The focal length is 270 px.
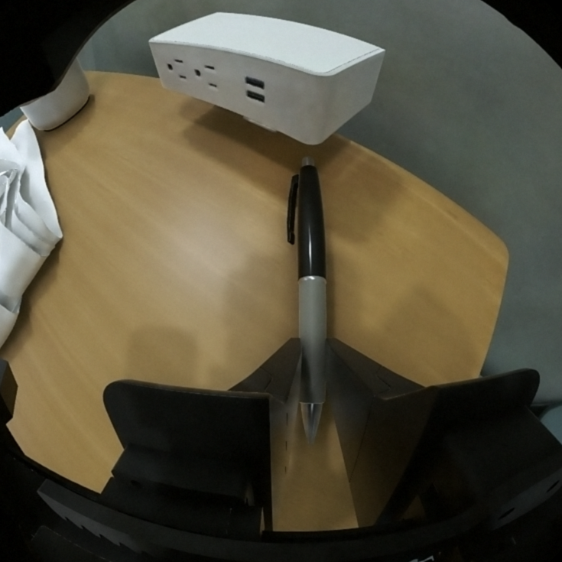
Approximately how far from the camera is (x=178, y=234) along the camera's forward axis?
15.1cm

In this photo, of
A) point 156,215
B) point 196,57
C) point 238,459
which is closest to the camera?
point 238,459

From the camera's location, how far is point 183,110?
0.641 feet

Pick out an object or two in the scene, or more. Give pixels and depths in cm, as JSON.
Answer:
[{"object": "white power outlet box", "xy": [303, 105], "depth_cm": 10.6}]

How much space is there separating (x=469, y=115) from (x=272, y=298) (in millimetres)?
240

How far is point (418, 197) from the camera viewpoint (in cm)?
16.6

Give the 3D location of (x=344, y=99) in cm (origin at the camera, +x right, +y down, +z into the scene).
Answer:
(3.3, -9.2, 11.3)

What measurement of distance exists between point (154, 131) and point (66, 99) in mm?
146

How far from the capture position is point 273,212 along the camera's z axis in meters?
0.16

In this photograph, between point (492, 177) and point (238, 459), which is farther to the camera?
point (492, 177)

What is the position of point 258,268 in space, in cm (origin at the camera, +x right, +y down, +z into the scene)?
(-1.2, -0.7, 14.4)

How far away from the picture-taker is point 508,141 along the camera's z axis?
0.16 m

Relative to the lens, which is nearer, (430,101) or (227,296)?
(227,296)

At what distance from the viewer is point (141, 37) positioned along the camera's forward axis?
27.4cm

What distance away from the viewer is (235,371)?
0.412ft

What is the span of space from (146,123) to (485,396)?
27.3cm

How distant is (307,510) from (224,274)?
13.4cm

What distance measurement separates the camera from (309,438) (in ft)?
0.31
